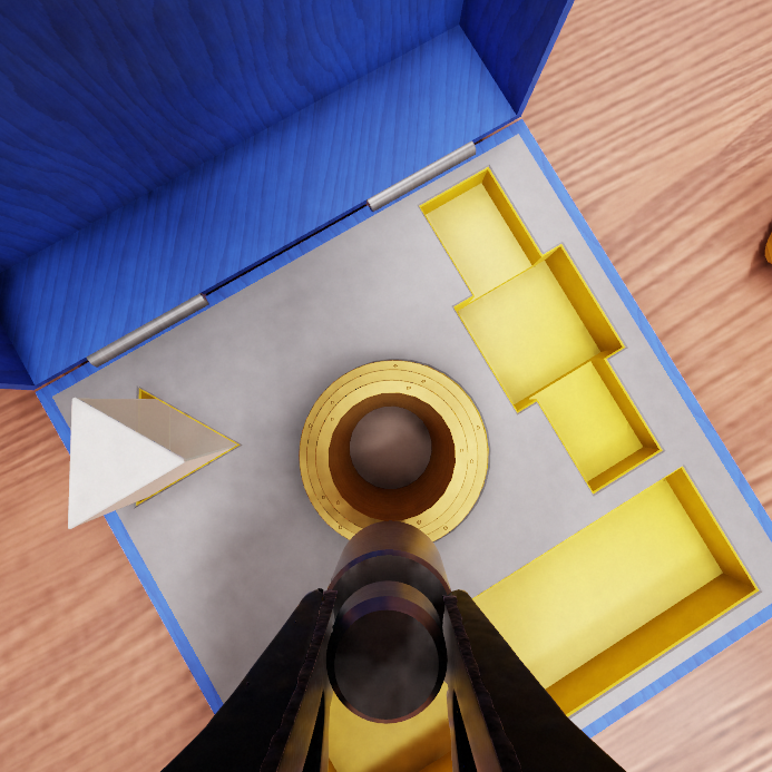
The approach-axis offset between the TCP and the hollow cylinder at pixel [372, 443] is 0.08 metres.
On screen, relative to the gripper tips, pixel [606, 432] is higher.
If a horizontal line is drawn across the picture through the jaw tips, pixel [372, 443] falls above it.
